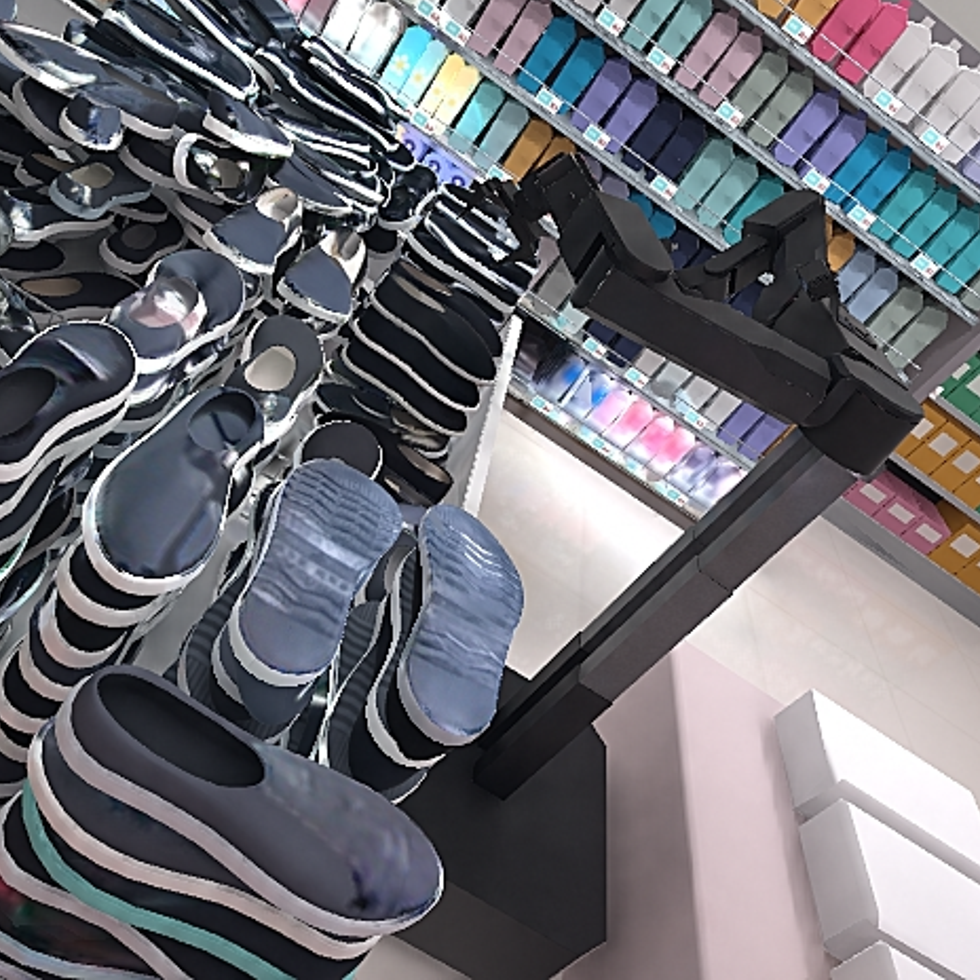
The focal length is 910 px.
real length of the dark slipper at (127, 748)?
[a] 12.7cm
[b] 6.3cm
[c] 25.9cm
Answer: [c] 25.9cm
How far do you reckon the slipper at (453, 262) is from the dark slipper at (127, 748)?
[a] 136.9cm
[b] 247.5cm
Answer: [a] 136.9cm
Which object lies further away from the lens, the slipper at (453, 262) or the dark slipper at (127, 748)?
[a] the dark slipper
[b] the slipper
Answer: [b] the slipper
